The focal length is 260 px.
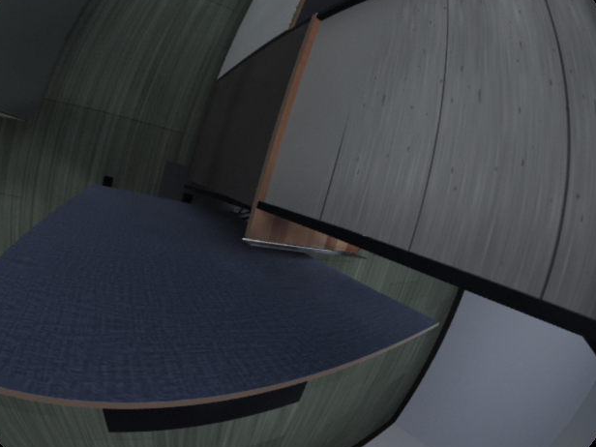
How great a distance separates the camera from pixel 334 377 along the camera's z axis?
1.631 meters

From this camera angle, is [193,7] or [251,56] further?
[193,7]

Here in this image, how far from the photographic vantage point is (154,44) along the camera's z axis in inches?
22.52

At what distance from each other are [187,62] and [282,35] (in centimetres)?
43.3

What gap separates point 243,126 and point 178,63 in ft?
1.529

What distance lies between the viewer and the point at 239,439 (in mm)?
1234

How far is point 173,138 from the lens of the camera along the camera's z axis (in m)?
0.708

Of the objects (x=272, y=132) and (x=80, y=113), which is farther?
(x=80, y=113)

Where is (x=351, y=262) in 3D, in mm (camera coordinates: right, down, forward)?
(294, 215, 1369)

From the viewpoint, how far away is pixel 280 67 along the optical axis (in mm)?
385

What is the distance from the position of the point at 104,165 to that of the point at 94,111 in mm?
172

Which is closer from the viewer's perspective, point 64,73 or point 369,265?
point 64,73

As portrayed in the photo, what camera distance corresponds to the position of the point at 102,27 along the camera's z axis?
44.8cm

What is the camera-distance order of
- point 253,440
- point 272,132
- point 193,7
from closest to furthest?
1. point 272,132
2. point 193,7
3. point 253,440

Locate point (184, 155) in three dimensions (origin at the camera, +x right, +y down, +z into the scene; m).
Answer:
(-0.364, -0.218, 0.742)

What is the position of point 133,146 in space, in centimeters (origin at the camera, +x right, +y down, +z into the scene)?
(-49.9, -23.2, 63.7)

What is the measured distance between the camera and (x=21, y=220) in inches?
17.66

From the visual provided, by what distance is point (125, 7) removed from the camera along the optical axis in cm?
46.3

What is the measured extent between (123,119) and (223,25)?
18.41 inches

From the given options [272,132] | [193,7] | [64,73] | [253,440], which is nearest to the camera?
[272,132]

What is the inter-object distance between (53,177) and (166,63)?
1.630ft

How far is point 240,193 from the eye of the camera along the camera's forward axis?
40.8 cm

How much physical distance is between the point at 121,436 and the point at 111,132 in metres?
1.413
